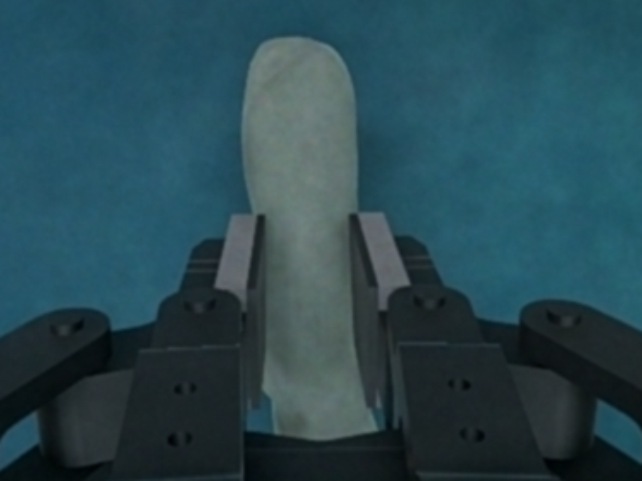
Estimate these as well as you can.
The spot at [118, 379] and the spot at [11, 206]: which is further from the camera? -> spot at [11, 206]
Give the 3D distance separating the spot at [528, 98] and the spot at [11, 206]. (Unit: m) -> 0.137
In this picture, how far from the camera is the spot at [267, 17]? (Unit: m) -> 0.205
